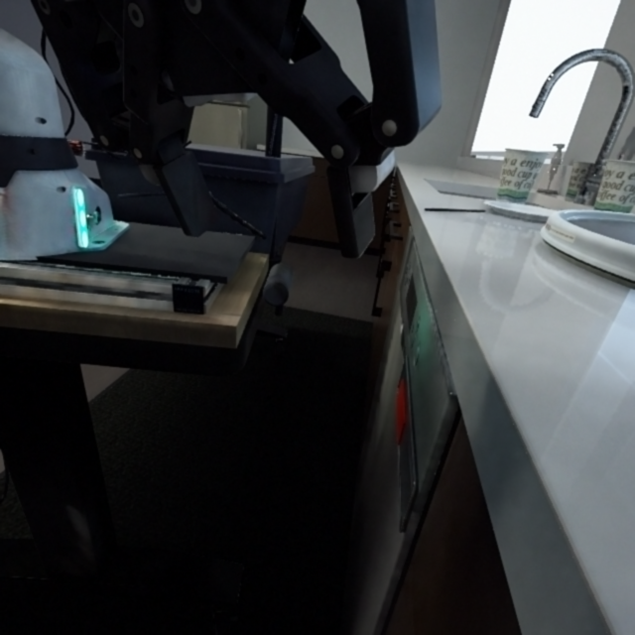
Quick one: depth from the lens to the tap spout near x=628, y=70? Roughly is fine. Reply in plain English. Approximately 95 cm.
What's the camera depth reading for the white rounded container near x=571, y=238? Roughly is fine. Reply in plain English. About 37 cm.
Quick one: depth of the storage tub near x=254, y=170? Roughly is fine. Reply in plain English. Maybe 65 cm.
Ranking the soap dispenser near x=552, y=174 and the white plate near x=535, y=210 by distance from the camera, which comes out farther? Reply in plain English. I'd go with the soap dispenser.
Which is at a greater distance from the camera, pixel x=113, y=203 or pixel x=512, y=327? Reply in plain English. I think pixel x=113, y=203.
